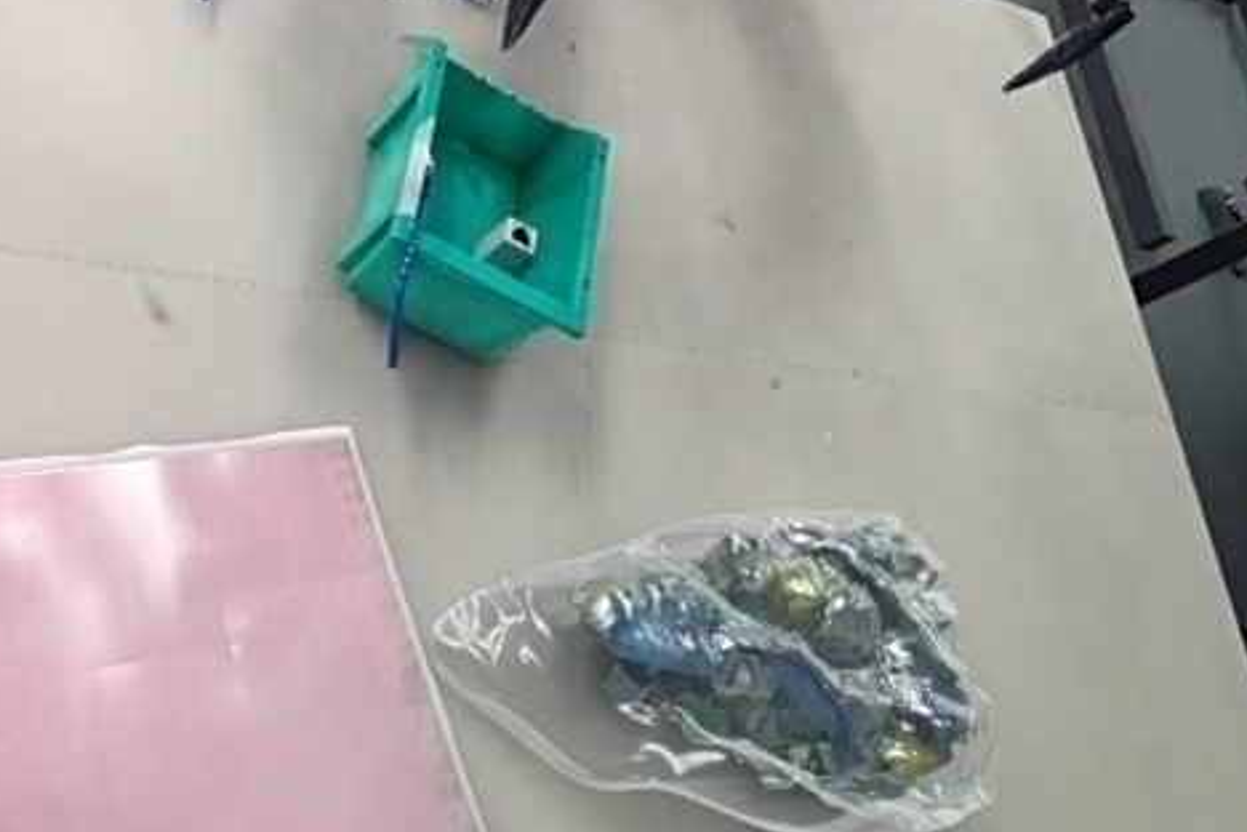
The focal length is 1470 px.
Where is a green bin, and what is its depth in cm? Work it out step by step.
Location: (520, 174)
Edges: (370, 177), (599, 230)
Size in the image = √((599 - 370)² + (230 - 177)²) = 235 px
Physical size ≈ 13.0 cm
Depth = focal length × physical size / size in the image = 1470 × 13.0 / 235 = 81.3 cm
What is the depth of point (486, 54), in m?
0.929
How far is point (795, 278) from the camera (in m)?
1.020
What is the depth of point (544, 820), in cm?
75.2
